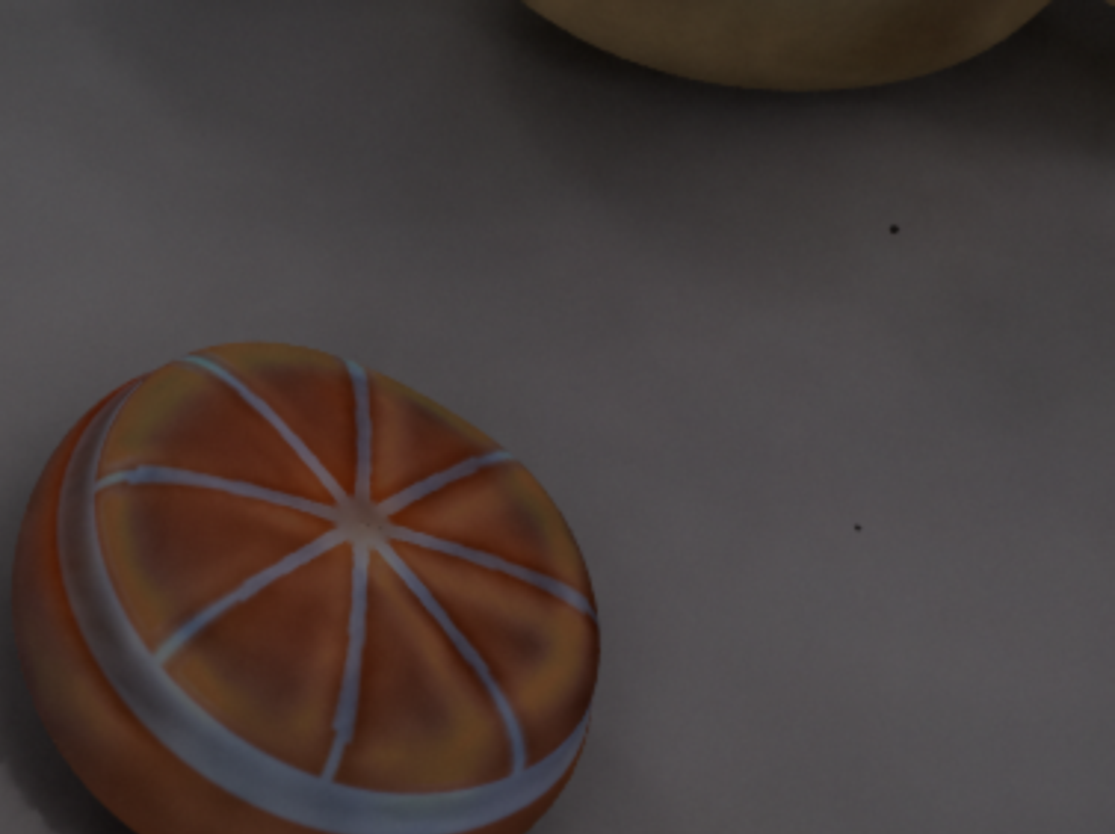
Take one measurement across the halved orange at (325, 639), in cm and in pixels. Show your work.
Actual span ≈ 6.1 cm
Edge pixels: (32, 493), (576, 765)
Apparent span = √((576 - 32)² + (765 - 493)²) = 608 px
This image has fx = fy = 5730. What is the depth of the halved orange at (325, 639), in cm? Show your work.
Distance from the camera = focal length · actual span / apparent span = 5730 · 6.1 / 608 = 57.5 cm
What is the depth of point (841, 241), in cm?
65.7
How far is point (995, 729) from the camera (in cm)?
62.2
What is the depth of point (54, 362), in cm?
61.7
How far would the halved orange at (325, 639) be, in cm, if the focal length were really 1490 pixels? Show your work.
Distance from the camera = focal length · actual span / apparent span = 1490 · 6.1 / 608 = 14.9 cm
